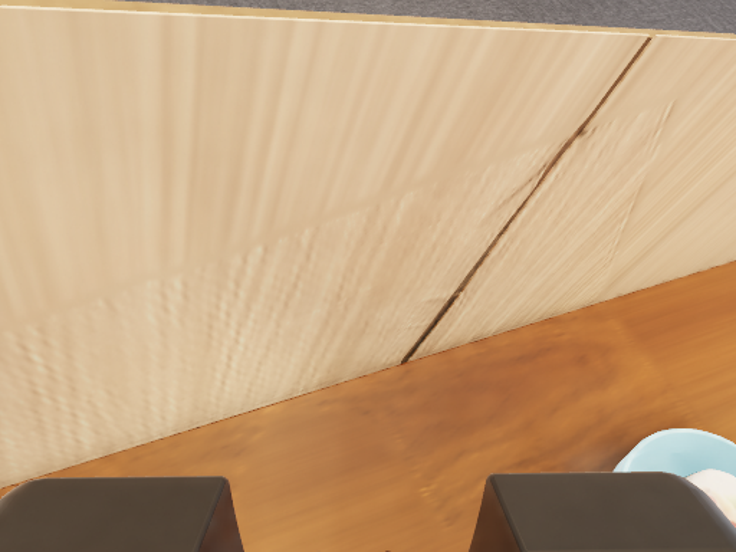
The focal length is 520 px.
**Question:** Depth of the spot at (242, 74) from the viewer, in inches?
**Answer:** 4.1 inches

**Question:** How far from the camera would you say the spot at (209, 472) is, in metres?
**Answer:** 0.227 metres

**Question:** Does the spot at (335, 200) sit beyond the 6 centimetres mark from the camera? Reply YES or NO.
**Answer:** YES

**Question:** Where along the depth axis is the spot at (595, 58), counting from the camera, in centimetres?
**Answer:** 13.5 centimetres

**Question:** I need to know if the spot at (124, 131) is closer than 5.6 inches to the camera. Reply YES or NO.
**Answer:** YES

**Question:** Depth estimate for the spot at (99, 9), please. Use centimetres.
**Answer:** 8.7 centimetres

